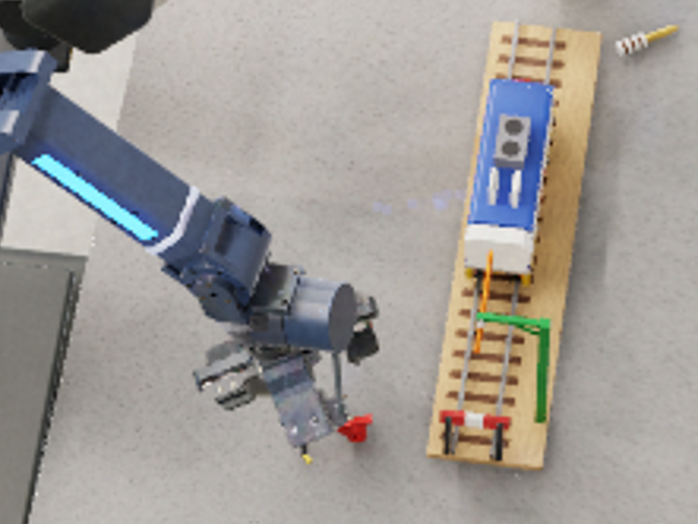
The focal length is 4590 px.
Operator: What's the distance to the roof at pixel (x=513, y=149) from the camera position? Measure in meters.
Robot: About 4.23 meters.
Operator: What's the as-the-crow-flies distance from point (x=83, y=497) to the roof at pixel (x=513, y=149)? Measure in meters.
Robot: About 0.51 meters.
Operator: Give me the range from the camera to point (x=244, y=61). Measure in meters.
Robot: About 4.42 meters.
